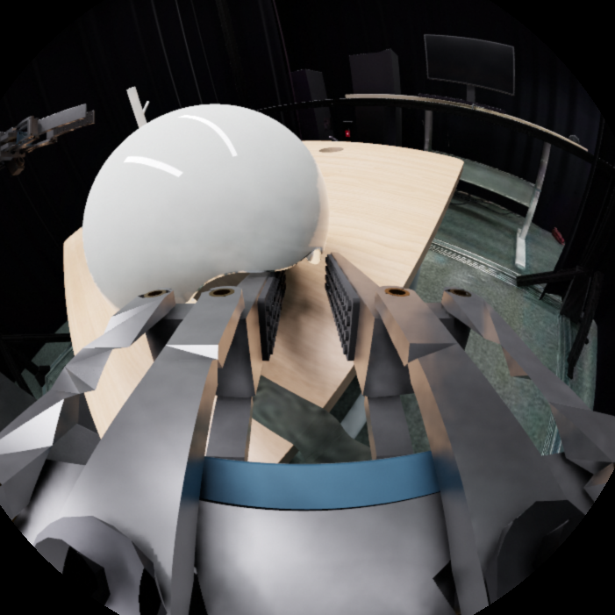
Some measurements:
Tell me how far into the scene the white egg shaped bowl at [175, 168] sits, measured from the camera. Measure in inches. A rough figure will do. -> 2
What's the distance from my viewpoint to the spot at [538, 266], in inches? A rough figure will do. -> 39
Could you estimate how far the spot at [303, 157] is from the camera, in inches? A rough figure will do. -> 3
The spot at [320, 313] is how far from the camera, in inches? A rough figure will do. -> 6
